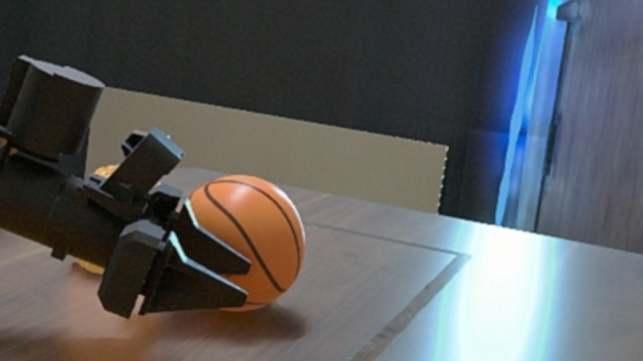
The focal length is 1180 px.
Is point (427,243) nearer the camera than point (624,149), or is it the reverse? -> Point (427,243)
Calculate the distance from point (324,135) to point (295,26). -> 28 centimetres
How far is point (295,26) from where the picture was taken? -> 286 centimetres
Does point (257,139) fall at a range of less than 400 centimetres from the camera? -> Yes
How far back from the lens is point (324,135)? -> 283 centimetres
